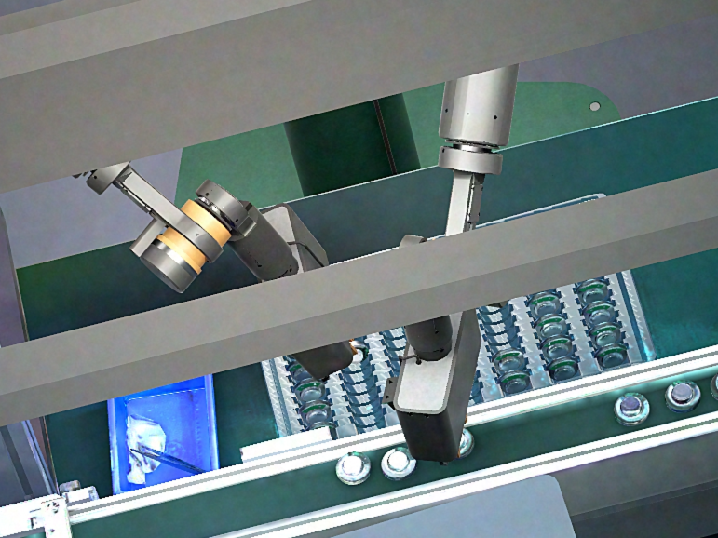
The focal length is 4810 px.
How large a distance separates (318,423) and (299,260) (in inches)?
7.11

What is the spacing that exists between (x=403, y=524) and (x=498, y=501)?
8.3 cm

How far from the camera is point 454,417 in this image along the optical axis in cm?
430.3

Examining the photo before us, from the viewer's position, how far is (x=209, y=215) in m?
4.321

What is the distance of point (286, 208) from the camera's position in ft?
14.711

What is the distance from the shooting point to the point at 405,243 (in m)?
4.174

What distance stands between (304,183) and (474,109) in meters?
0.992

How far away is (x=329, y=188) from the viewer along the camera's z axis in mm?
5083

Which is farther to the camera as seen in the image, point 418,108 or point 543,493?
point 418,108

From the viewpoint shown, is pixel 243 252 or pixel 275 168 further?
pixel 275 168

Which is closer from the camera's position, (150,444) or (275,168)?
(150,444)

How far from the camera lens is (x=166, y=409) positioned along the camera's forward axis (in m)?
4.622

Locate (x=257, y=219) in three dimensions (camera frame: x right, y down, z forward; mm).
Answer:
(-92, -45, 4366)

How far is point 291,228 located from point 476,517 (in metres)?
0.511

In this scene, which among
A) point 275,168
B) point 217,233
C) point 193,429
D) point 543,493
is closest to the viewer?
point 543,493

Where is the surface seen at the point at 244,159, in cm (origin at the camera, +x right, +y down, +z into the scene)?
(-12.9, -12.4, 542.5)

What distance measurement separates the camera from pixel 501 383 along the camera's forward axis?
4.546 meters

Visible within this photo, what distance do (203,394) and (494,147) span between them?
58.3 centimetres

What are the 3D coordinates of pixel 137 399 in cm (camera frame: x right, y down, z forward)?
(-21.4, 12.6, 463.3)

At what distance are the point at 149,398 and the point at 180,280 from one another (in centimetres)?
33.5

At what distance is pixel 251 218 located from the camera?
4.369 meters

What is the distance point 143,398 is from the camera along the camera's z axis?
15.198 feet

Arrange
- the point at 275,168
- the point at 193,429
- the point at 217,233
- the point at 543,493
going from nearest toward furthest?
the point at 543,493
the point at 217,233
the point at 193,429
the point at 275,168
